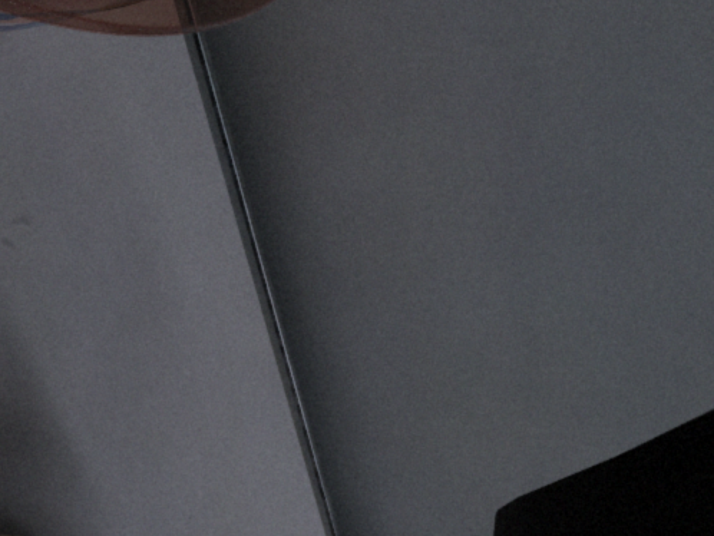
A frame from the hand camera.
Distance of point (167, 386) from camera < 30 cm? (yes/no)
no

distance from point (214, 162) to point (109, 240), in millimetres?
150 mm

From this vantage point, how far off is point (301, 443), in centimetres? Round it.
71 cm

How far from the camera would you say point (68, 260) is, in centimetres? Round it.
37 cm

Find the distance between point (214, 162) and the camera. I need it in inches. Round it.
21 in

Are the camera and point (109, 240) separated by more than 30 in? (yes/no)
no

